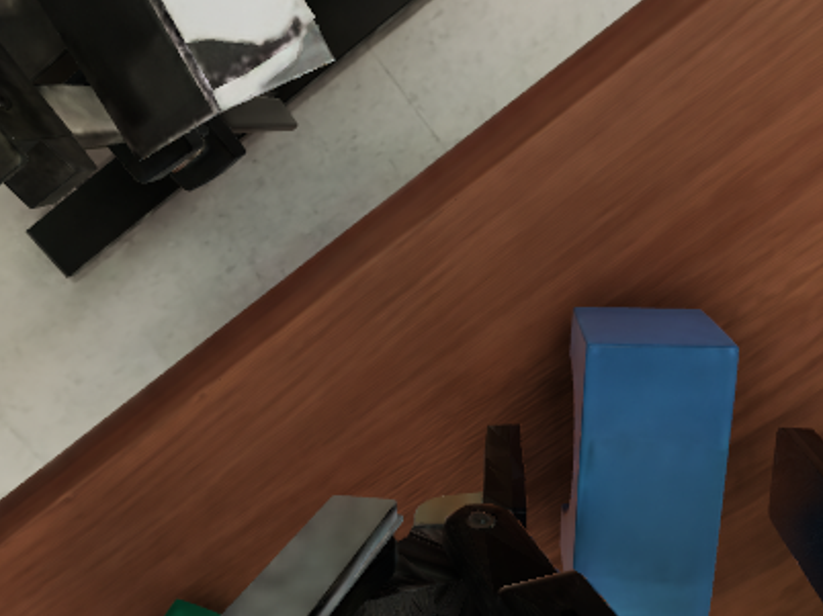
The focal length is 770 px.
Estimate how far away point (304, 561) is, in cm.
10.0
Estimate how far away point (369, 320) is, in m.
0.17
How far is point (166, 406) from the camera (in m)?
0.18
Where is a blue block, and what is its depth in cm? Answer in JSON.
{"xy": [621, 490], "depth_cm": 15.2}
